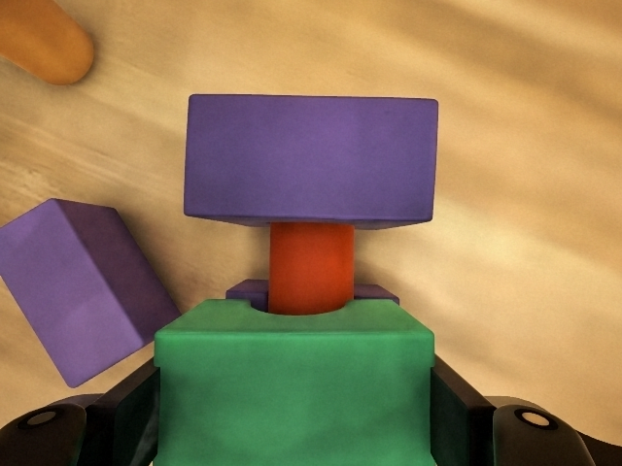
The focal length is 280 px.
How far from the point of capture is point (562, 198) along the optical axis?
158 millimetres

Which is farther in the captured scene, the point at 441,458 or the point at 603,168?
the point at 603,168

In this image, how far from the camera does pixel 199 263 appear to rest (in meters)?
0.16

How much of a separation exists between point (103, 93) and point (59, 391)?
0.17 m

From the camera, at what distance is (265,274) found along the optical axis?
0.517 ft

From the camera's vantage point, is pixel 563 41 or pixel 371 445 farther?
pixel 563 41

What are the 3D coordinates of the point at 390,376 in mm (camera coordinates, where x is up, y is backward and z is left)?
(-38, -72, -21)

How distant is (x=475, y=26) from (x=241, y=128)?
16.6 centimetres

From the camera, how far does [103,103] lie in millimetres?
160

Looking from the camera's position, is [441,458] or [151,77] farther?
[151,77]

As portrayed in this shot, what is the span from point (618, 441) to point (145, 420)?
9.47 inches

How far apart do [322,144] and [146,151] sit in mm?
127

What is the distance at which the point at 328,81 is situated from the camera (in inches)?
6.29

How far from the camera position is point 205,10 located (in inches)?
6.34

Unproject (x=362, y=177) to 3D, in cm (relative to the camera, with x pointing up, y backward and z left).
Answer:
(1.6, -8.1, -1.5)

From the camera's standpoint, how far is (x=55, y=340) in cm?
11.9

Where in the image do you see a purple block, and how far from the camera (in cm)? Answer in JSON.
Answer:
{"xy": [91, 258], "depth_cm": 12.0}

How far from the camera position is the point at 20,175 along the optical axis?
0.523 ft
